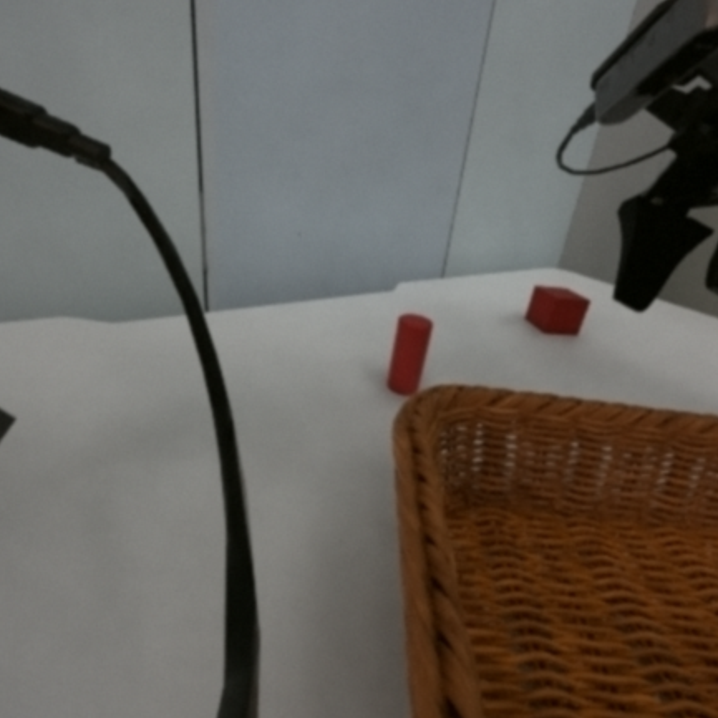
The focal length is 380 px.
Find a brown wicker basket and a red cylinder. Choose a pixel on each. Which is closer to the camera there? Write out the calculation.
Brown wicker basket: at (426, 499), depth ~ 12.8 cm
Red cylinder: at (413, 354), depth ~ 28.6 cm
Depths: 12.8 < 28.6
Closer: brown wicker basket
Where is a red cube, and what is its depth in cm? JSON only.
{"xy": [564, 309], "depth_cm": 45.6}
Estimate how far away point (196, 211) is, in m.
0.383
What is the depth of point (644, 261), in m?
0.252
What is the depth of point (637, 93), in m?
0.217
